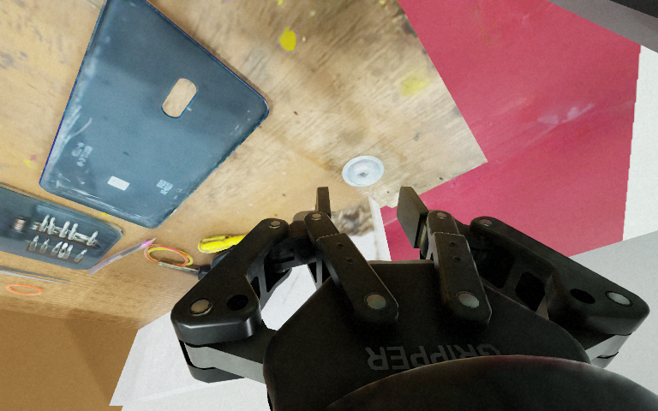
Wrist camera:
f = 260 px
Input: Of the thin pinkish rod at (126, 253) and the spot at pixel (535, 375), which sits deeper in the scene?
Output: thin pinkish rod at (126, 253)
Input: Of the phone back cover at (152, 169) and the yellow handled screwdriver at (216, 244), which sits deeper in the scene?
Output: yellow handled screwdriver
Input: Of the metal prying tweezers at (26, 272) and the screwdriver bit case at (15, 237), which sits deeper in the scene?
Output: metal prying tweezers
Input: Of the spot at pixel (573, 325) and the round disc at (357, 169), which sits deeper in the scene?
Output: round disc at (357, 169)
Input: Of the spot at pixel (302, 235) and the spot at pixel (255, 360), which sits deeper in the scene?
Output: spot at pixel (302, 235)
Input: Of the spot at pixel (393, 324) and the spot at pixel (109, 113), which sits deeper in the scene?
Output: spot at pixel (109, 113)
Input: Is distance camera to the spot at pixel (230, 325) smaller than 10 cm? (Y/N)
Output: Y
